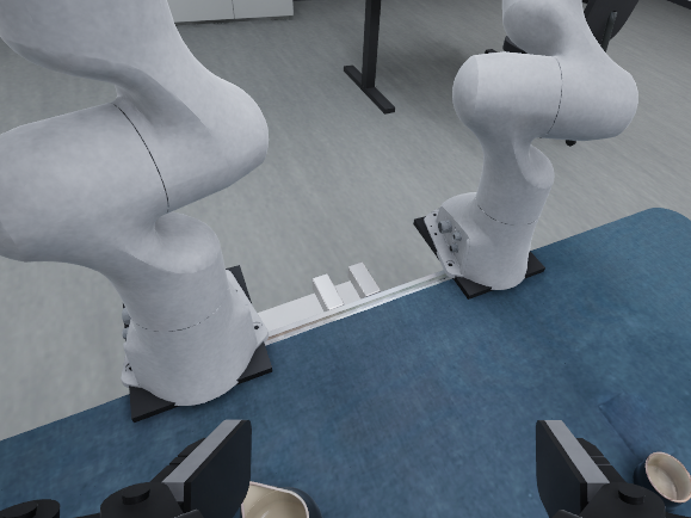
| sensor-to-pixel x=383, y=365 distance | 692 mm |
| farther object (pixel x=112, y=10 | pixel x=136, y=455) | pixel x=136, y=455 |
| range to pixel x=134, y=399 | 654 mm |
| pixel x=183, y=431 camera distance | 637 mm |
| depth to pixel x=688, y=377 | 670 mm |
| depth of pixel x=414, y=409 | 647 mm |
